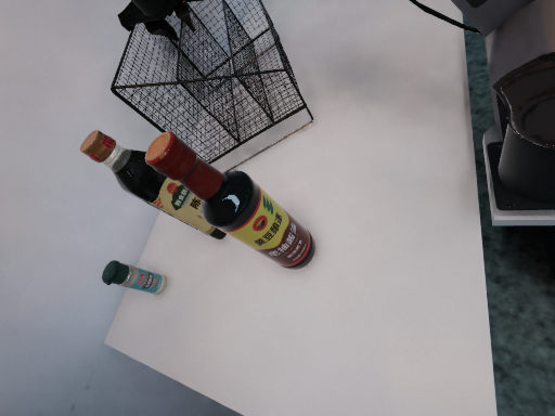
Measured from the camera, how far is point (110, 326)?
52.1cm

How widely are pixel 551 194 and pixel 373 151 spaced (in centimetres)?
20.9

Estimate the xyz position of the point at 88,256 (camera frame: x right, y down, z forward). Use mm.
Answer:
(-351, 89, 494)

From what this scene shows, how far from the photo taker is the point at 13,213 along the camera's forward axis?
1.348 ft

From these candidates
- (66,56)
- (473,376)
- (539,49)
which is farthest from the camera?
(66,56)

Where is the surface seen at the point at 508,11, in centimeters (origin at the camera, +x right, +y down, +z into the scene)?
(12.9, -10.9, 14.8)

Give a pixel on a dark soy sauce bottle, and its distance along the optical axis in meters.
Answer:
(275,231), 0.290 meters

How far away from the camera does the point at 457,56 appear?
401 mm

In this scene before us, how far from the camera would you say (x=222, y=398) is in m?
0.345

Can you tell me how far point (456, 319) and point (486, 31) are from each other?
0.244 m

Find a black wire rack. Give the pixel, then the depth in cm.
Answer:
(195, 15), 61.8 cm

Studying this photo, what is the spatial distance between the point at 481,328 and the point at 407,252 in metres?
0.096

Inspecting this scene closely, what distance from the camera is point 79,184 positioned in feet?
1.595

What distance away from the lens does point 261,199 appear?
0.265 m

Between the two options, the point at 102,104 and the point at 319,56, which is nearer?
the point at 102,104

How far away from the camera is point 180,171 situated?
0.209 meters

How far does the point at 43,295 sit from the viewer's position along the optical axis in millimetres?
438

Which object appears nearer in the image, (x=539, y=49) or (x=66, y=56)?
(x=539, y=49)

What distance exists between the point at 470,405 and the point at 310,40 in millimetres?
696

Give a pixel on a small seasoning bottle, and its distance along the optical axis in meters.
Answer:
[108,275], 0.421 meters
